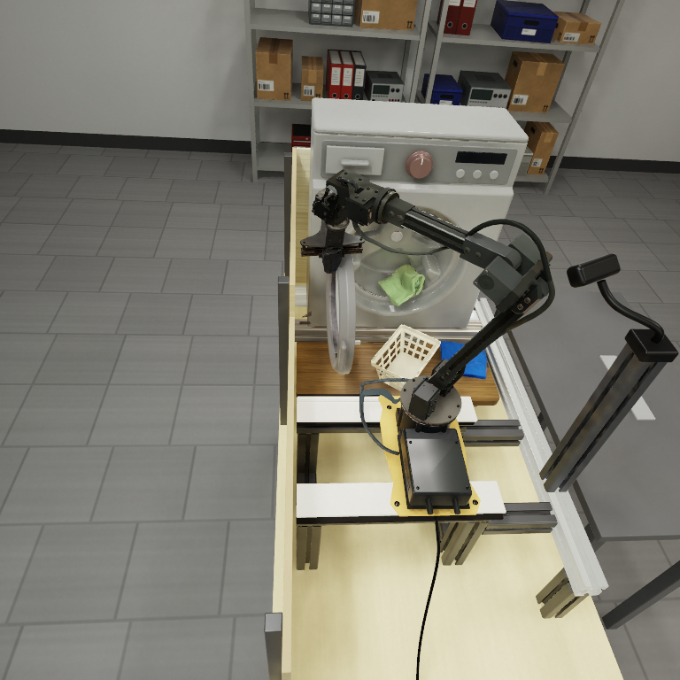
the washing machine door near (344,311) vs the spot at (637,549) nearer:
The washing machine door near (344,311).
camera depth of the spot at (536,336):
1.4 meters.
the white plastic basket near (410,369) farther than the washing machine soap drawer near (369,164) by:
0.2 meters.
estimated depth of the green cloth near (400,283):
1.1 meters.
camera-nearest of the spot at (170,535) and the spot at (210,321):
The spot at (170,535).
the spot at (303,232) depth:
1.4 meters.
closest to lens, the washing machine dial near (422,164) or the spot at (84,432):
The washing machine dial near (422,164).
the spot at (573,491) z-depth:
1.9 meters.
